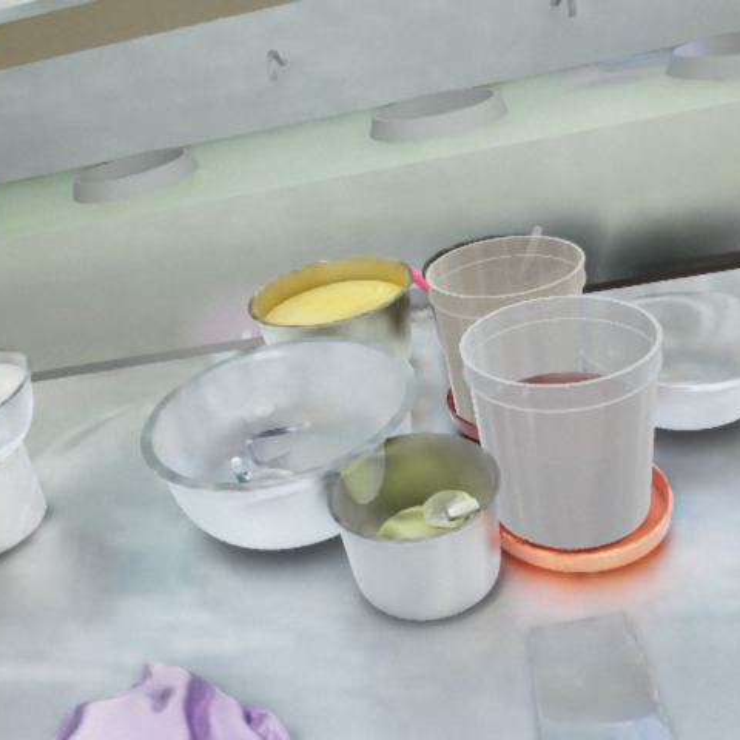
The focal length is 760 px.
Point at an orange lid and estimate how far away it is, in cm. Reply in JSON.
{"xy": [572, 561], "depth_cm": 55.7}
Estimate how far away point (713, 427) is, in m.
0.679
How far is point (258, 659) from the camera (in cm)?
55.6
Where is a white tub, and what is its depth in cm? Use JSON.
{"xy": [10, 518], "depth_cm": 72.7}
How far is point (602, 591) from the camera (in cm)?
54.5
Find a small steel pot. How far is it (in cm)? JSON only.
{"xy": [410, 575], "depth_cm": 52.9}
